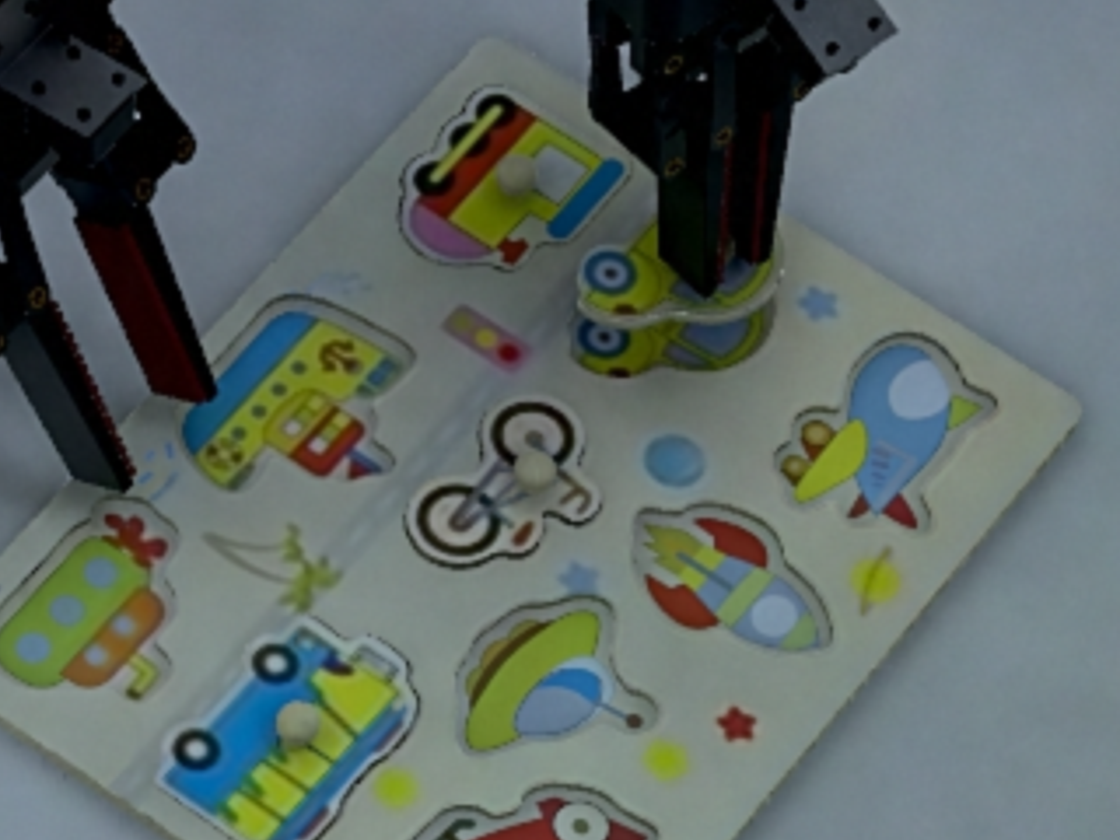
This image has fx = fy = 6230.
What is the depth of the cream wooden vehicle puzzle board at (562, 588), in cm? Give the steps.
True span ≈ 23.0 cm
Edges: (226, 311), (790, 776)
Span in pixels = √((790 − 226)² + (776 − 311)²) = 731 px
Distance from the camera = focal length × true span ÷ span in pixels = 6230 × 23.0 ÷ 731 = 196.0 cm
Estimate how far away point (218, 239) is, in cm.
194.4
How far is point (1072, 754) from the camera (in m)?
1.873
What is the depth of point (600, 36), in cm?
180.2
